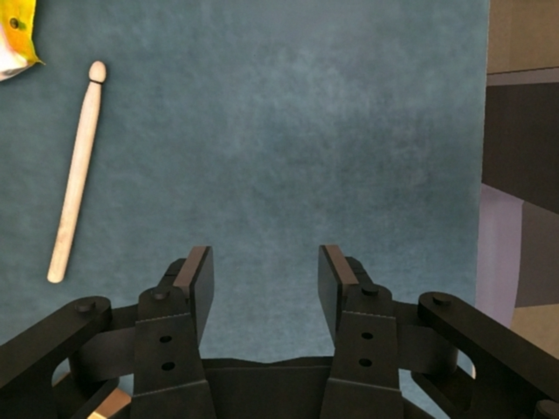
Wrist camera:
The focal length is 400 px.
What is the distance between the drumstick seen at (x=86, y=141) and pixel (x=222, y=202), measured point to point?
5.7in
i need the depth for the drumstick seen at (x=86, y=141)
15.3in
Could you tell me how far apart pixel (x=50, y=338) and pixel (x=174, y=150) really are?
13.1in
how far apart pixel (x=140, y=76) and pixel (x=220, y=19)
3.7in
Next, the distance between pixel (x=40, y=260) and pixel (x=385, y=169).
15.3in
